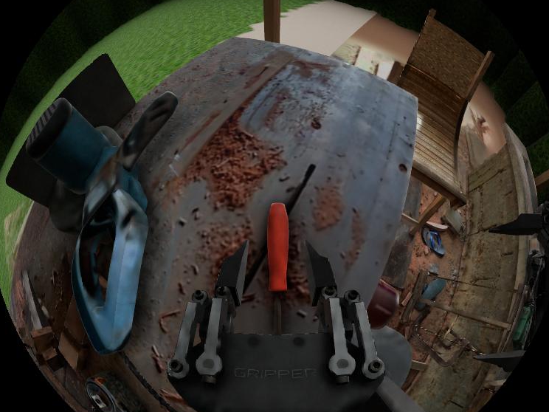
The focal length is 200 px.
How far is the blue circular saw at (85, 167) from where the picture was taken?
about 16.7 cm
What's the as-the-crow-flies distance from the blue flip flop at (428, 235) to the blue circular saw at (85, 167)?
about 158.6 cm
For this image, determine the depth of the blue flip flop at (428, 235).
about 106.3 cm
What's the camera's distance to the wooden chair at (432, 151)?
about 77.9 cm
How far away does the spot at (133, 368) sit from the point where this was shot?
about 11.8 cm
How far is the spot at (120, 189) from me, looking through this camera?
about 17.4 cm
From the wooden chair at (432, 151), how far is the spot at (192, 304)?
about 115.5 cm
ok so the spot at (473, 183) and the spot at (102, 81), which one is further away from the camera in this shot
the spot at (473, 183)
